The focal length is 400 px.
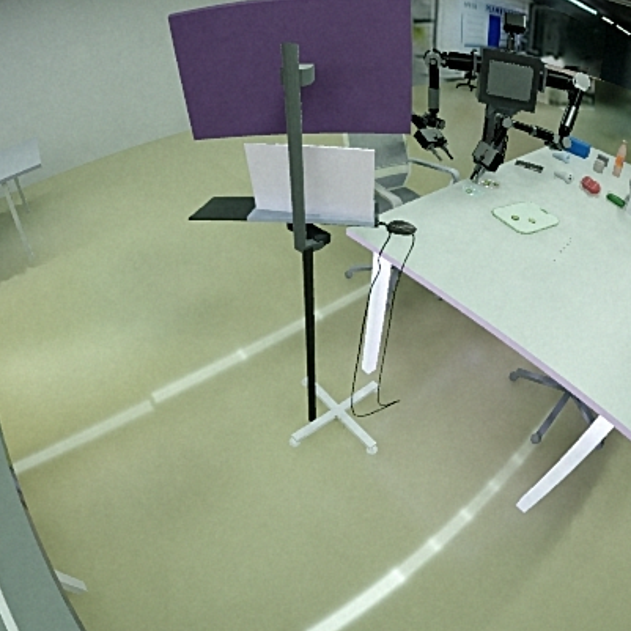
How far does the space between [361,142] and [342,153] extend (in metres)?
1.20

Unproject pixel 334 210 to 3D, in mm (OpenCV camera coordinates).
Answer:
(53, -282, 1041)

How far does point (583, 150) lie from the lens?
2032mm

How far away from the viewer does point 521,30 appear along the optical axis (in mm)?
1341

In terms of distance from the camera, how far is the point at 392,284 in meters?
2.17

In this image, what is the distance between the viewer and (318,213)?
3.488 ft

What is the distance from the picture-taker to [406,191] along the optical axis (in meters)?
2.18

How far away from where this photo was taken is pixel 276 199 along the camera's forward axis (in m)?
1.06

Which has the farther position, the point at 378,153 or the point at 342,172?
the point at 378,153

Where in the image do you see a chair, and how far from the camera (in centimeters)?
(535, 439), 148.7 centimeters

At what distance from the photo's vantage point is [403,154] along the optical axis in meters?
2.09

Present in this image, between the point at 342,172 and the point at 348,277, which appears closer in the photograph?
the point at 342,172

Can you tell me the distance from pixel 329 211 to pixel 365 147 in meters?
1.14

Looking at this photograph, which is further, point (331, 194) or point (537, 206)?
point (537, 206)

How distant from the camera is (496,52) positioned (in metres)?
1.45

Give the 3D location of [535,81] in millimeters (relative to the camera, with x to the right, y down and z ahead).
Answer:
(1090, -1088, 1476)

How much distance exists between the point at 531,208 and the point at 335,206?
1004mm

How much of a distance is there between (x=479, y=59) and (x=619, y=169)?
1.18 meters
